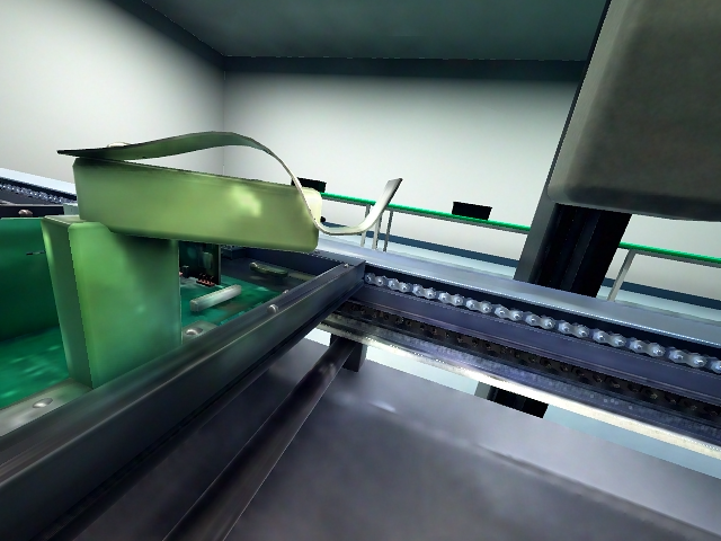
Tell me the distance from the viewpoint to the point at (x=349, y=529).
13.4 centimeters
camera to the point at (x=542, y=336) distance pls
17.4 centimeters
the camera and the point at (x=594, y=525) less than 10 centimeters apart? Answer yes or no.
No
